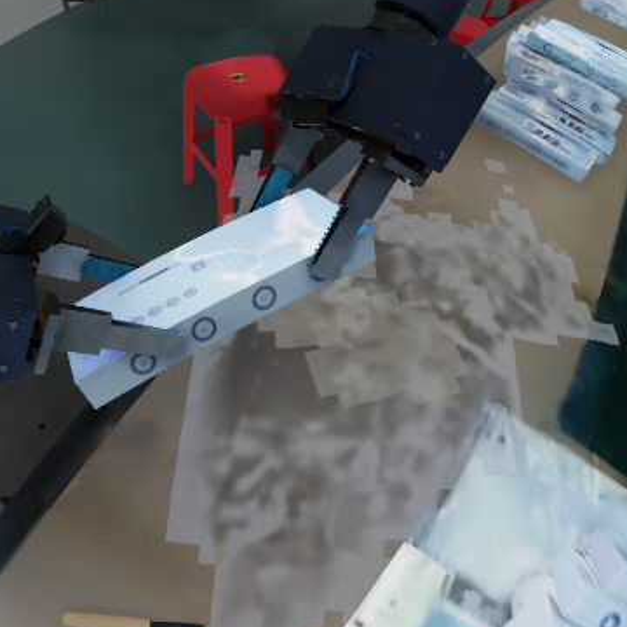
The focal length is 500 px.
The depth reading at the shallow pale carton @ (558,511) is 0.405 m.
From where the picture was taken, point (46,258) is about 0.327 m away.
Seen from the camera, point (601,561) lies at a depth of 0.335 m.
